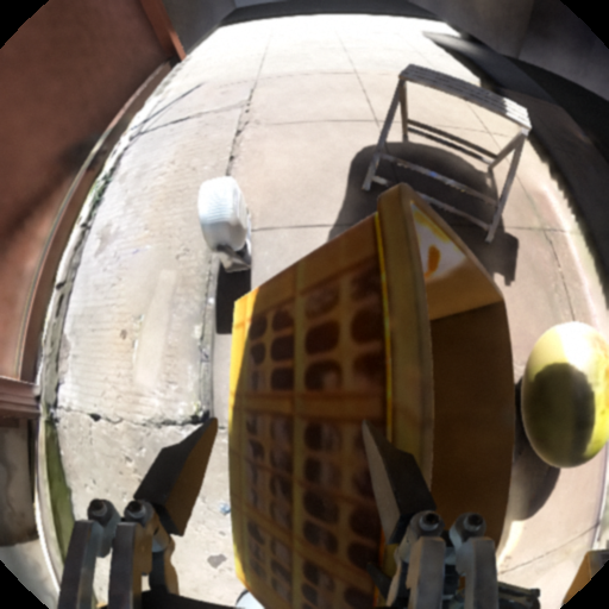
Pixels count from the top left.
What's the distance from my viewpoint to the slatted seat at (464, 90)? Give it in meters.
0.46 m
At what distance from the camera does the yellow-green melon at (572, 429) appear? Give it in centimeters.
28 cm
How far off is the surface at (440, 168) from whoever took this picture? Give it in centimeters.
74 cm
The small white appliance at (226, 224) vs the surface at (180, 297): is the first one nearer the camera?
yes
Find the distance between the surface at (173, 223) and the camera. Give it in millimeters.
739 mm
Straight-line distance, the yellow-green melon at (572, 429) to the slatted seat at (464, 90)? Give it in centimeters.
79 cm
